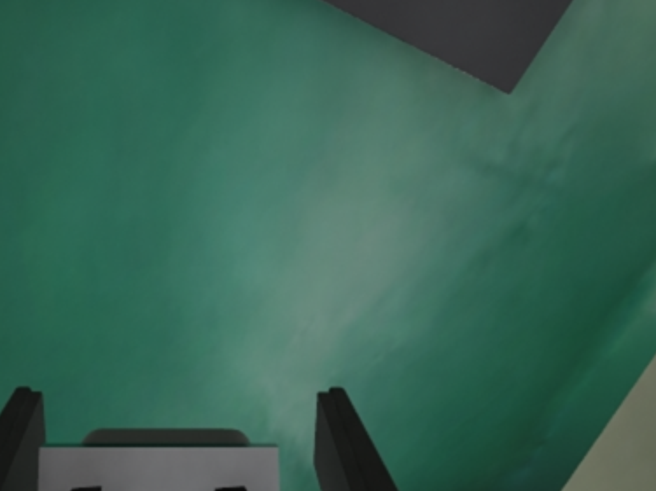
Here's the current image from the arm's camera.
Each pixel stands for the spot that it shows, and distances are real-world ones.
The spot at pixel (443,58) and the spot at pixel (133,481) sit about 19.9 cm from each other.
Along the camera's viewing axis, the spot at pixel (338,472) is 14.6 cm out.
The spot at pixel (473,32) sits 23.1 cm from the camera.
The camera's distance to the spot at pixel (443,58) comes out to 23.3 cm.
